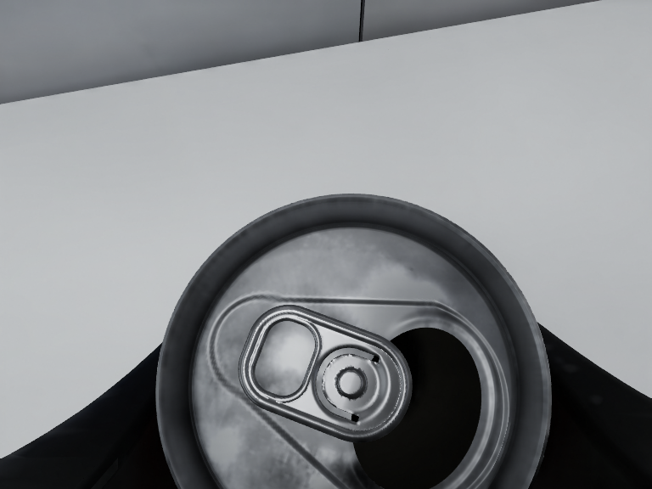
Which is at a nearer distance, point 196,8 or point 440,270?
point 440,270

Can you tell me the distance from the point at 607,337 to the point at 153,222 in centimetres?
21.5

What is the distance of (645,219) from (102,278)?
0.836 ft

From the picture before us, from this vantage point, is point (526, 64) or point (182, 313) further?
point (526, 64)

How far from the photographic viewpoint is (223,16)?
264 mm

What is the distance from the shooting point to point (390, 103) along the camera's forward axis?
28.2cm

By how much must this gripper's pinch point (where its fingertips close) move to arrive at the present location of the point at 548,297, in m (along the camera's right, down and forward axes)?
(0.096, 0.001, 0.136)

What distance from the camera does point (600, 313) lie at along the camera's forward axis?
10.17 inches

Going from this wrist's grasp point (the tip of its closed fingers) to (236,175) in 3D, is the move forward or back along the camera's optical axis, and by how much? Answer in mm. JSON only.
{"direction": "forward", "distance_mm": 154}

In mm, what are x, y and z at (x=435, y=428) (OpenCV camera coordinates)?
(28, 48, 150)

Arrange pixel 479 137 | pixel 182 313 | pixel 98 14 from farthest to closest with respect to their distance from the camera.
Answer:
pixel 479 137, pixel 98 14, pixel 182 313

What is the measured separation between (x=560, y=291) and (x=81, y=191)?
0.758 ft

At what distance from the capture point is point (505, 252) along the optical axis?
0.871 feet

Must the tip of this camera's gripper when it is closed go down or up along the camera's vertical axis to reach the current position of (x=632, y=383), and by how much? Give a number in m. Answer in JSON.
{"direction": "down", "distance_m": 0.038}

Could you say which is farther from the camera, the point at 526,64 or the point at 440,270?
the point at 526,64

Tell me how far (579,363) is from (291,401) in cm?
4.8

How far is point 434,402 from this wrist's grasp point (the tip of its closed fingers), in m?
0.057

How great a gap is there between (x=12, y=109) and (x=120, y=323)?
0.124 meters

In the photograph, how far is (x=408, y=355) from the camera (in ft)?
0.699

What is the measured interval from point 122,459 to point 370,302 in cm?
3.9

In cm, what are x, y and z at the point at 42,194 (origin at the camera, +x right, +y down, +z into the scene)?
(-13.8, -2.4, 28.0)

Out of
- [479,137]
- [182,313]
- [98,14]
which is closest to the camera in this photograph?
[182,313]

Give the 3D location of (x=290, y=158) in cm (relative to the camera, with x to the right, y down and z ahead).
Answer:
(-1.7, -4.2, 27.9)

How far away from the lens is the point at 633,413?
3.08 inches

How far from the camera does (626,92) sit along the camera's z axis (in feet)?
0.913

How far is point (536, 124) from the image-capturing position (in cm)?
27.7

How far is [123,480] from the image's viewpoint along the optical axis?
7.4 cm
